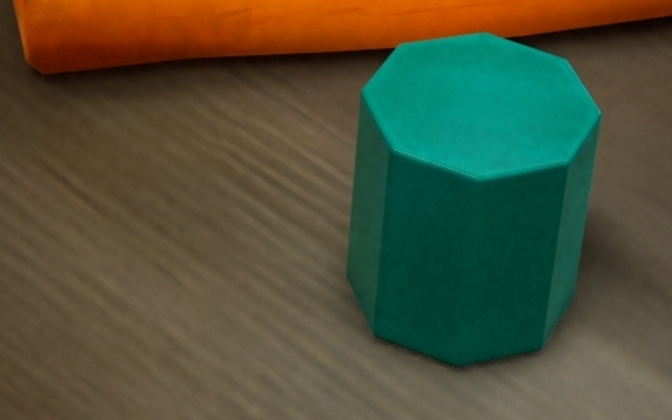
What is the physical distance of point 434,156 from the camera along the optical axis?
41.7 cm

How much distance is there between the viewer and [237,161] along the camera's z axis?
0.48 metres

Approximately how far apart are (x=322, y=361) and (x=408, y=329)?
0.050ft

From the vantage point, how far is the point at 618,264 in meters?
0.46

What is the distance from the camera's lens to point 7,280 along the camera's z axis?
17.74 inches

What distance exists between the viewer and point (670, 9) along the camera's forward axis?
1.689 feet

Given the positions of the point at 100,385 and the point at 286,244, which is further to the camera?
the point at 286,244

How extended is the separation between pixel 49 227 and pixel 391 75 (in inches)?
2.80

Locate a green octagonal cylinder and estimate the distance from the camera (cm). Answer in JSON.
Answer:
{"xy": [452, 164], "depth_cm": 41.6}

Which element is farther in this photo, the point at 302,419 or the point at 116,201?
the point at 116,201

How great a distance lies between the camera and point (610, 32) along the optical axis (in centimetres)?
51.9

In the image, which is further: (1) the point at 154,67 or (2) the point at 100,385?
(1) the point at 154,67

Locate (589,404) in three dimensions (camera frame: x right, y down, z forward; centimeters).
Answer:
(4.2, 3.2, 43.5)

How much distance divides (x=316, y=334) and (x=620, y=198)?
0.07m

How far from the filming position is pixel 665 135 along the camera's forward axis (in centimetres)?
49.4

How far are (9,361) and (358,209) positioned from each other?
63 millimetres

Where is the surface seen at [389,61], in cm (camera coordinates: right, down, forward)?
(0.9, -2.5, 43.6)

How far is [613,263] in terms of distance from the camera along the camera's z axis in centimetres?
46.4
